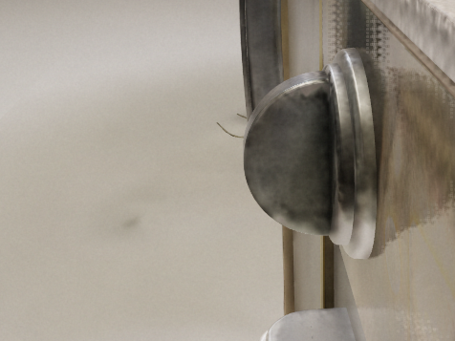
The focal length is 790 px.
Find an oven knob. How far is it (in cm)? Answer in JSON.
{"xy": [288, 152], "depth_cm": 20.3}
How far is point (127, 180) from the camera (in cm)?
149.2
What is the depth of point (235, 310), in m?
1.055
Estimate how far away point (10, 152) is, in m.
1.639
